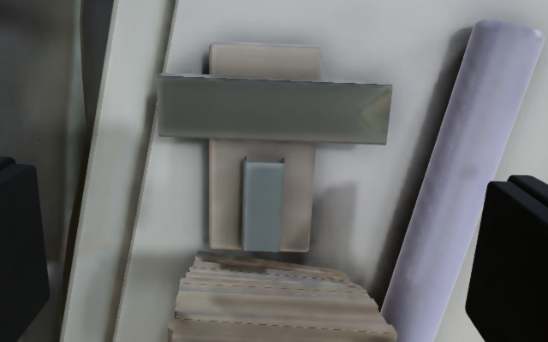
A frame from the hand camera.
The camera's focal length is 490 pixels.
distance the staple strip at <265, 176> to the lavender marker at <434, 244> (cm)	4
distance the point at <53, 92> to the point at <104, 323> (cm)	7
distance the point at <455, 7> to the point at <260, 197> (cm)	6
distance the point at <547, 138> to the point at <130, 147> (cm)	11
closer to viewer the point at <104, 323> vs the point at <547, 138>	point at <547, 138>
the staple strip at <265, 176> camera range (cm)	11
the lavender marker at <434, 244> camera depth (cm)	12
